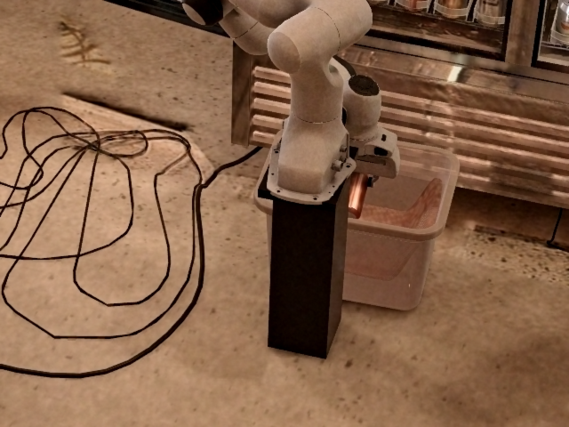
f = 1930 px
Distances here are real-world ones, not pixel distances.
For the log: distance between the spot at <271, 18> and the spot at <336, 322>? No need to be exact. Say it as you would aloud.
Three feet.
Quick one: depth of the spot at <317, 286>? No need to be exact. Say it as you would aloud.
Fourteen feet.
Using depth, how far is the spot at <371, 157> from the spot at <288, 19>? No need to be exact. Say it as you would aloud.
Two feet.
What's the distance from my viewpoint to the spot at <288, 19>? No need to be exact. Say it as you would aloud.
Thirteen feet.
Estimate the distance from the camera to the spot at <271, 18>. No need to be exact. Say it as you would aloud.
Thirteen feet.
depth of the spot at <388, 132>
No need to be exact. Say it as you would aloud.
Fifteen feet.
Compute the depth of the spot at <351, 100> in camera coordinates. No need to be exact. Say it as you would aloud.
Fourteen feet.
